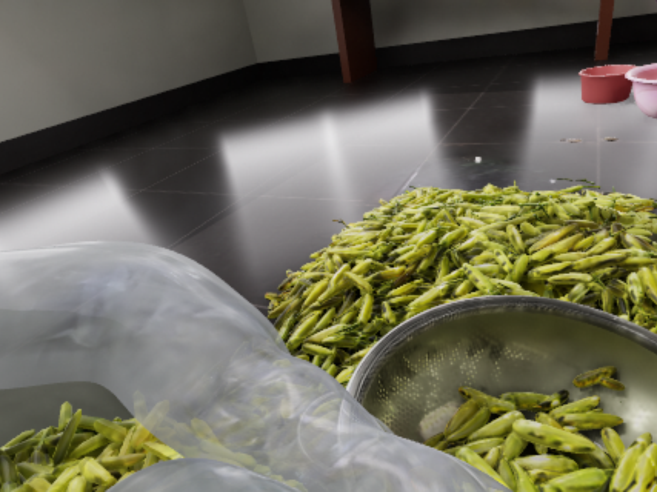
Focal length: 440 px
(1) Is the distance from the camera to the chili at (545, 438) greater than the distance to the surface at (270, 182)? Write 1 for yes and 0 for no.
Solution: 0
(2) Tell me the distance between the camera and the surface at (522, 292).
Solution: 41.7 centimeters from the camera.
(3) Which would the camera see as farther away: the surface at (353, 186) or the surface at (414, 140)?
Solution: It's the surface at (414, 140).
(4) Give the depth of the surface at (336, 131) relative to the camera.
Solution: Somewhere near 131.2 centimeters.
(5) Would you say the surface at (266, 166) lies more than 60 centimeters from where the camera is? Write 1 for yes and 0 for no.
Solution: 1
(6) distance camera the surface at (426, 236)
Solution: That's 50.4 centimeters.
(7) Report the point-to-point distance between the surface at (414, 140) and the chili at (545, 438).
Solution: ~89.2 centimeters
